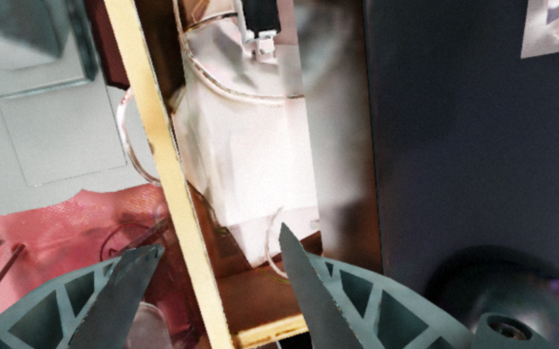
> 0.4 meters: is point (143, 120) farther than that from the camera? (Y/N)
N
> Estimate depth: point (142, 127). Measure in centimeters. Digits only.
78.7
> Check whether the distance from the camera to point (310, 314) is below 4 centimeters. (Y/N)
N
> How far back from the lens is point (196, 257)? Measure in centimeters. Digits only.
22.2
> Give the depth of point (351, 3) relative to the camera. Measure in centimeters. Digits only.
15.6
